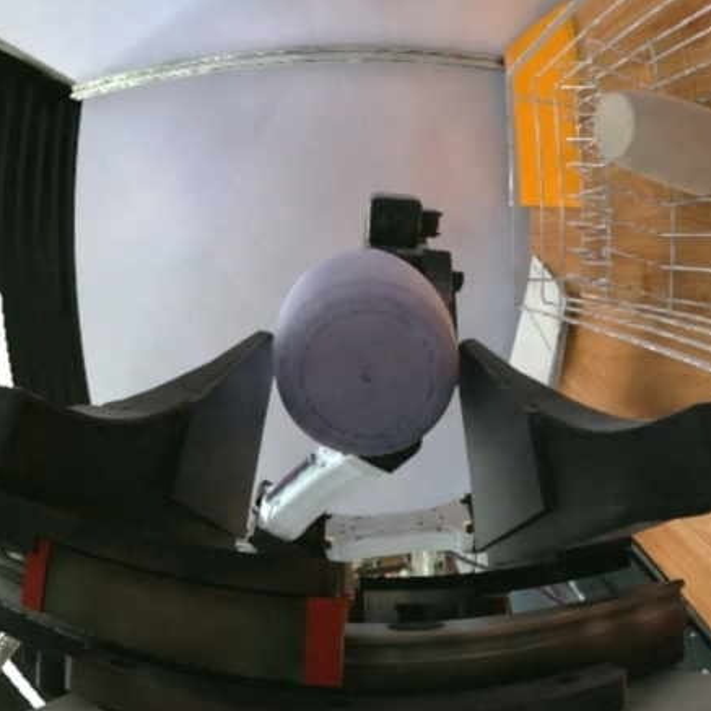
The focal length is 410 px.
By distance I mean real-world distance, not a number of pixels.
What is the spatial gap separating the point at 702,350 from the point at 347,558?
48.9 centimetres

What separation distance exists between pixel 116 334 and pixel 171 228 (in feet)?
0.850

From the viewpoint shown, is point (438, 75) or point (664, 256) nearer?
point (664, 256)

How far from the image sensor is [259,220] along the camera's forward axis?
0.730 m

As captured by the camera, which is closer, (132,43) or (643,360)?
(643,360)

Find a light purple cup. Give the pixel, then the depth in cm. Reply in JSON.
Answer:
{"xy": [332, 352], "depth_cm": 11.4}

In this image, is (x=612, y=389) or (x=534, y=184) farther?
(x=534, y=184)

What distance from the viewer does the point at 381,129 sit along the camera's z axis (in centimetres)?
69.2

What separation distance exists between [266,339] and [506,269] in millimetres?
723

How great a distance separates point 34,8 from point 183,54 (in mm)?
325

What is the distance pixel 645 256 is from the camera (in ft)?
1.191

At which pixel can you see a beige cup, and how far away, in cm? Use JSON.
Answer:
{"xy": [666, 145], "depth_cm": 19.9}

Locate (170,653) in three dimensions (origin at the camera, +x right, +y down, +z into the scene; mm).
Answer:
(-15, 25, 26)

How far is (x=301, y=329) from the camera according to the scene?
0.370ft

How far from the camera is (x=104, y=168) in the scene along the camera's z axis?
0.691 meters

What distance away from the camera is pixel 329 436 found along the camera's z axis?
0.393 ft

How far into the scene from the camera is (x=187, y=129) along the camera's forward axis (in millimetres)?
680

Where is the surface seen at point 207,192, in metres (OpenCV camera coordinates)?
(-0.287, -0.310, 0.714)

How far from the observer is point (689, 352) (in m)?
0.304

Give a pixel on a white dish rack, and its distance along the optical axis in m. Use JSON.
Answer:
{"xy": [516, 233], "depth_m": 0.467}
